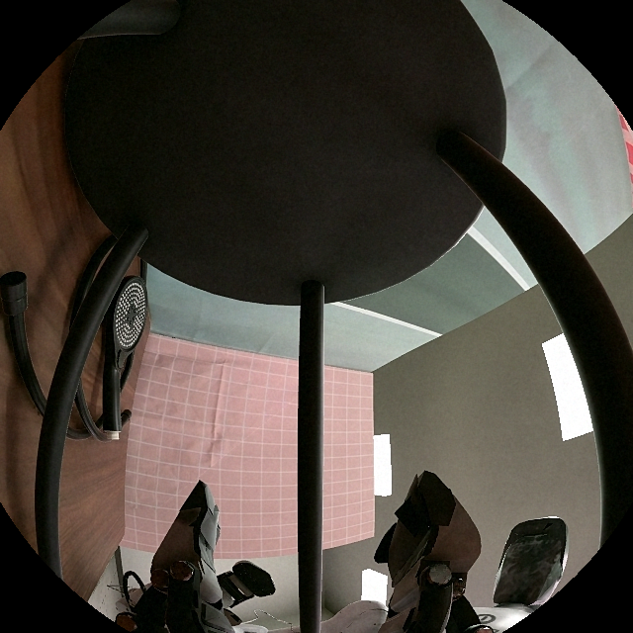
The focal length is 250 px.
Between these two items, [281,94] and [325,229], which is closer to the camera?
[281,94]

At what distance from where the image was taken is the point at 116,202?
0.141 meters

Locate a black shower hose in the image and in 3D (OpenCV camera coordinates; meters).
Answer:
[40,392], at (-0.230, 0.063, 0.111)

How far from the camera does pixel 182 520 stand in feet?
0.211

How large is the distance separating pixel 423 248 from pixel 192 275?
21.4 centimetres

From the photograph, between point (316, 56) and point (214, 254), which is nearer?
point (316, 56)

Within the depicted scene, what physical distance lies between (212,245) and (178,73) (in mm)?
138

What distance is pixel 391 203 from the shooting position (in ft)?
0.487

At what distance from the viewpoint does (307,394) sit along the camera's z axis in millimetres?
197

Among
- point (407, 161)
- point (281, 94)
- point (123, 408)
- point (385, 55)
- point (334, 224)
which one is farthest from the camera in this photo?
point (123, 408)

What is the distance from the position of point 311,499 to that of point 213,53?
294mm

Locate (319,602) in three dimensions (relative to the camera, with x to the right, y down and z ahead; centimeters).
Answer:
(0.3, 27.5, 12.9)

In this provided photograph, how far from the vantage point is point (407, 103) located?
8.8 centimetres

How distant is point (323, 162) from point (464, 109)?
86 mm

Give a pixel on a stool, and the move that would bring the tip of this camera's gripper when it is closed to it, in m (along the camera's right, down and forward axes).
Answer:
[306,208], offset (-0.002, -0.155, 0.060)

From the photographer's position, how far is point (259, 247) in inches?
7.64

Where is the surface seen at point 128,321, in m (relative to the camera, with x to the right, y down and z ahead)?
(-0.303, 0.009, 0.328)

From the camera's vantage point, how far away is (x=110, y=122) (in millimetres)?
84

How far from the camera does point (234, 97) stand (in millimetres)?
89
